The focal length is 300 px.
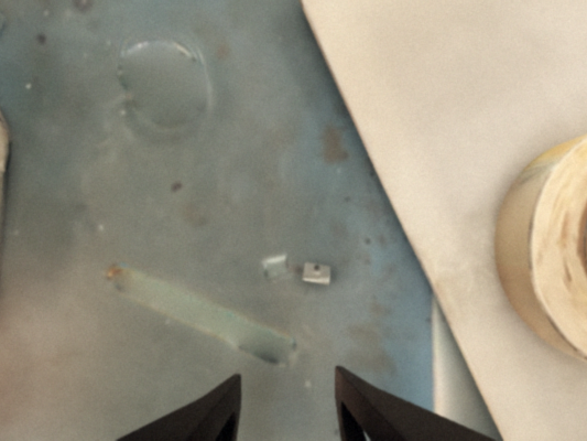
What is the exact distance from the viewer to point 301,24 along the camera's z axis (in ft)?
0.669

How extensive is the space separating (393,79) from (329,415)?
21.2cm

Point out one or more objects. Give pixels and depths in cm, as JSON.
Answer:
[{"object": "beige masking tape roll", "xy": [569, 298], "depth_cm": 15.1}]

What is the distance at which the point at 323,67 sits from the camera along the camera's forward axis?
0.202 m

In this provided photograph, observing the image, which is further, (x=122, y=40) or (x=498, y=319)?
(x=122, y=40)

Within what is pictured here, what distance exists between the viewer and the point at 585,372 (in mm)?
173

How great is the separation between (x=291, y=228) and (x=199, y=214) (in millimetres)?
61

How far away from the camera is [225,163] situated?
0.198 m

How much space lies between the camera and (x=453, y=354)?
0.629 feet

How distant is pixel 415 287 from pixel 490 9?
0.178m

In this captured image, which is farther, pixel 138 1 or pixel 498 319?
pixel 138 1

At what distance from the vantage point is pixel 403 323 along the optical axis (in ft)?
0.631

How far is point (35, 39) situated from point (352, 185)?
0.241 meters

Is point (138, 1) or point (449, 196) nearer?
point (449, 196)

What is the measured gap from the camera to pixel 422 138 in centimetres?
18.1

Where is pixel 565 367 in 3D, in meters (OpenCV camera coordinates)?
(0.156, 0.084, 0.174)

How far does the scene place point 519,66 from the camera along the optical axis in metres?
0.184

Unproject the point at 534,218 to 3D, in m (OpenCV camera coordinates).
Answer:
(0.122, -0.001, 0.153)
